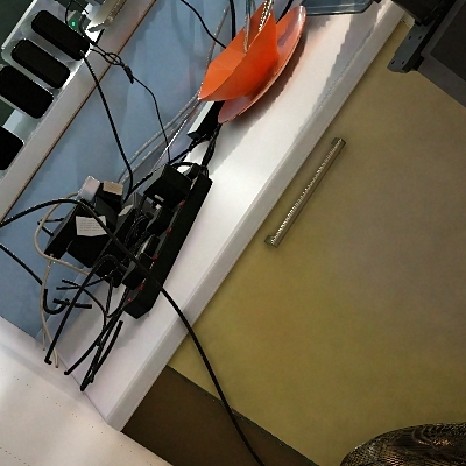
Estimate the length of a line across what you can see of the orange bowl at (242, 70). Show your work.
Real span ≈ 16.0 cm
Edge pixels: (211, 101), (276, 26)
Apparent span = √((276 - 211)² + (101 - 26)²) = 99 px
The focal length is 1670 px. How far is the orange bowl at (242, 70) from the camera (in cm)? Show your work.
Distance from the camera = focal length · real span / apparent span = 1670 · 16.0 / 99 = 269.9 cm
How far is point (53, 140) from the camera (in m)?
2.926
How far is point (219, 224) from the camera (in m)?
2.504
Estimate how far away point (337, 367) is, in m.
2.474
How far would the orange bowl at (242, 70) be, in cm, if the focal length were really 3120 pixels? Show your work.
Distance from the camera = focal length · real span / apparent span = 3120 · 16.0 / 99 = 504.2 cm
